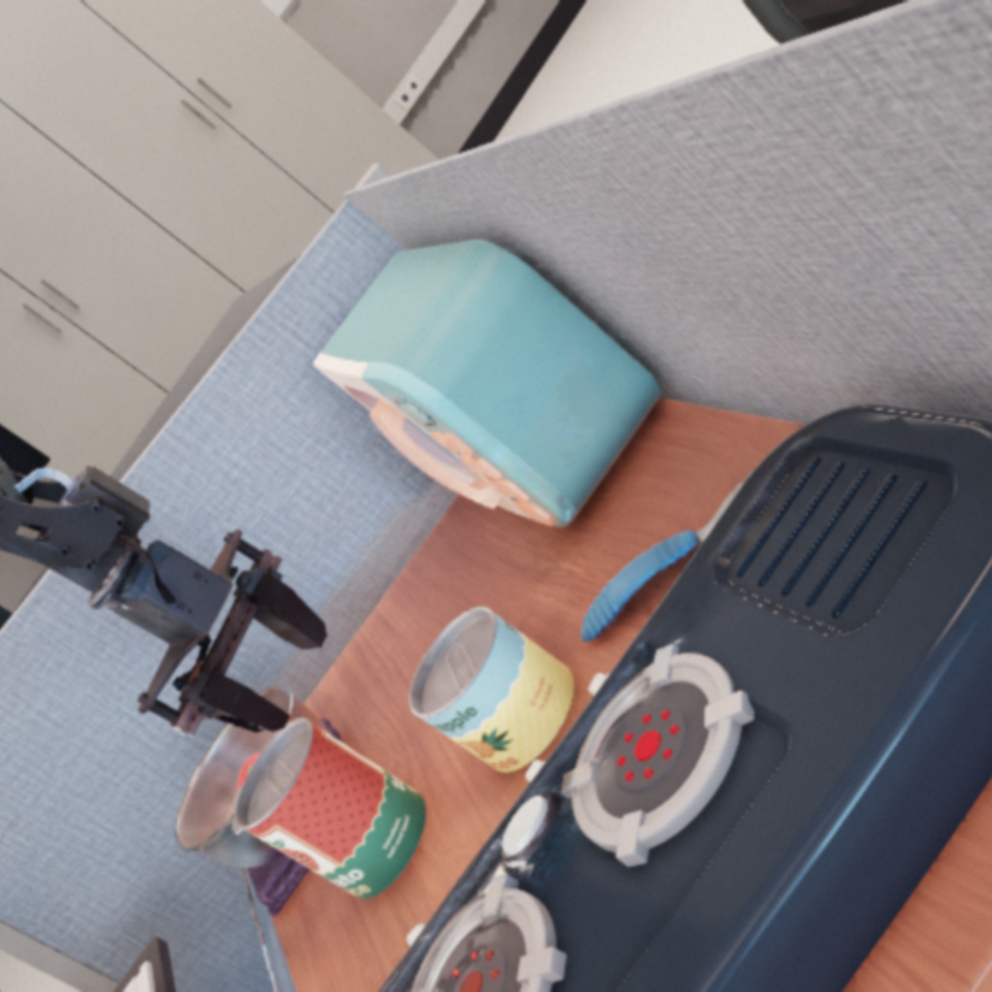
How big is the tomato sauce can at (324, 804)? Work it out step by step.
Real span ≈ 10.4 cm
Opposite edges: (251, 766), (414, 851)
Apparent span = √((414 - 251)² + (851 - 766)²) = 184 px
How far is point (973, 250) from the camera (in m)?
0.364
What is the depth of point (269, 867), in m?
0.741
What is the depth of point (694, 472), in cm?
65.1
